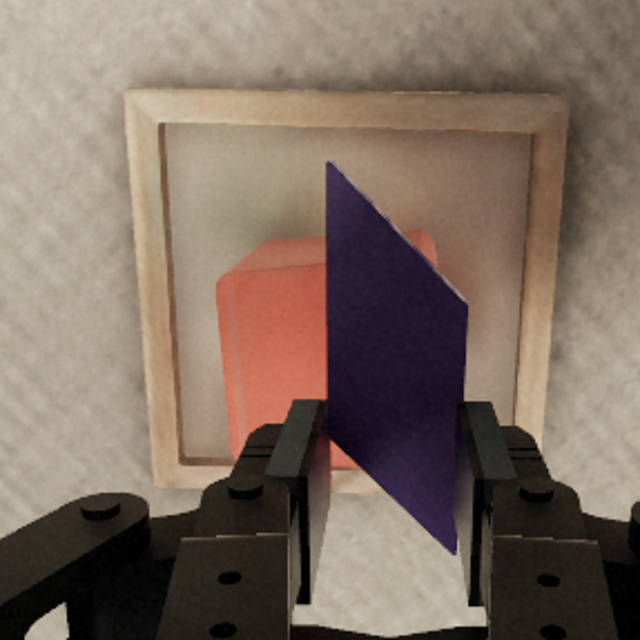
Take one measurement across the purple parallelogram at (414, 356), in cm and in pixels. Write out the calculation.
Physical size ~ 2.5 cm
Edge pixels: (326, 356), (465, 356)
Apparent size = 465 - 326 = 139 px
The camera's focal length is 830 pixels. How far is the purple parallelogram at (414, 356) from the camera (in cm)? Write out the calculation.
Distance from the camera = focal length * physical size / apparent size = 830 * 2.5 / 139 = 14.9 cm
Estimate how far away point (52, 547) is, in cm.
10.1
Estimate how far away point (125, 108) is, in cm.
22.8
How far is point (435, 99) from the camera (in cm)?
22.6
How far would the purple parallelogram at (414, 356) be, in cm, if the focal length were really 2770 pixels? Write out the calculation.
Distance from the camera = focal length * physical size / apparent size = 2770 * 2.5 / 139 = 49.8 cm
